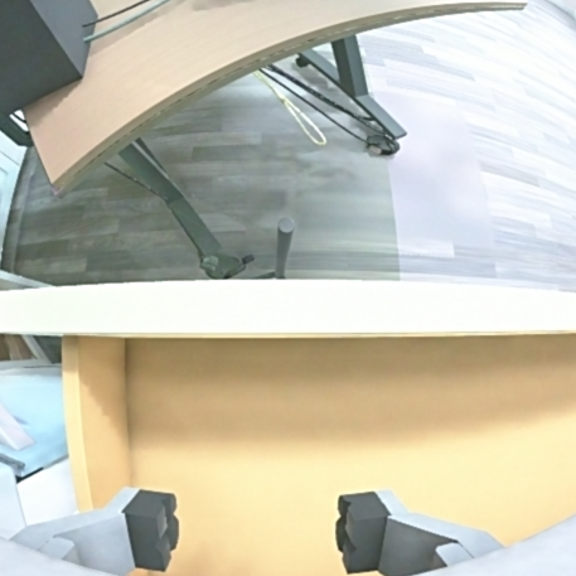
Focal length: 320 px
**Question:** Tell me the horizontal and vertical moves to align the end effector with the point at (185, 25). Round it. Tell me briefly.
**Answer:** 3 inches to the left and 15 inches up.

**Question:** Fingertips to the point at (261, 366), what's the distance? Round it. Answer in a sentence.
**Answer:** The gap is 4 inches.

**Question:** How far ahead, along the approach direction, is the point at (185, 25) from the gripper fingers? Round it. Answer in a sentence.
**Answer:** I'd say 5 inches.

